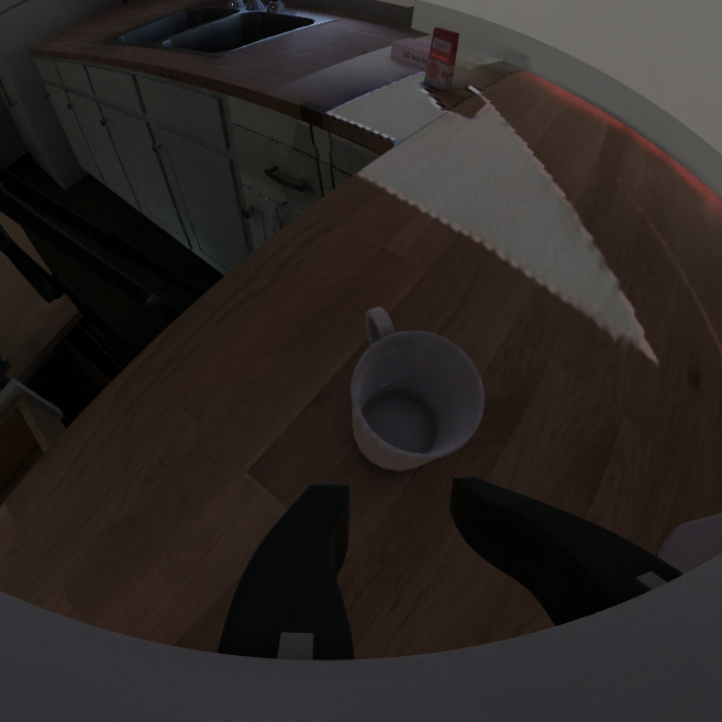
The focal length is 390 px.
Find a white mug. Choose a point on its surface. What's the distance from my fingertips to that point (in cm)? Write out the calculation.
Where the fingertips would meet: pixel (396, 499), depth: about 13.9 cm
White mug: pixel (408, 386), depth: about 29.9 cm
Ahead = object depth - fingertip depth = 29.9 - 13.9 = 16.0 cm
Right of the fingertips: about 3.5 cm
Down from the fingertips: about -2.6 cm
Total distance = sqrt(ahead^2 + right^2 + down^2) = sqrt(16.0^2 + 3.5^2 + (-2.6)^2) = 16.6 cm
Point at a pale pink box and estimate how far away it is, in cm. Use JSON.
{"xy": [399, 50], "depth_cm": 63.9}
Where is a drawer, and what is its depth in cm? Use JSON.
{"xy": [277, 170], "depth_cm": 72.8}
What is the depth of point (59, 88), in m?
1.152
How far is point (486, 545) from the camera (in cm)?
10.2
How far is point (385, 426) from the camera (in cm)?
29.6
